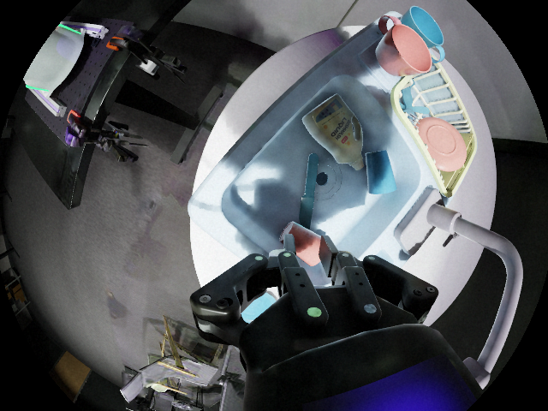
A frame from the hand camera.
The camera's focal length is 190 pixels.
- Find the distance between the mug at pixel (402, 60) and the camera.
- Maybe 115 mm.
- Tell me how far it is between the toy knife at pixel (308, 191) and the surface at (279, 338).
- Roughly 199 mm in a straight line.
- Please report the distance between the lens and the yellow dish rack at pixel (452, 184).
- Estimated at 202 mm.
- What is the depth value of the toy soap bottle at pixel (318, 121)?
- About 196 mm from the camera.
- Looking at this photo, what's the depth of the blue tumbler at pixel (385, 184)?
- Close to 214 mm.
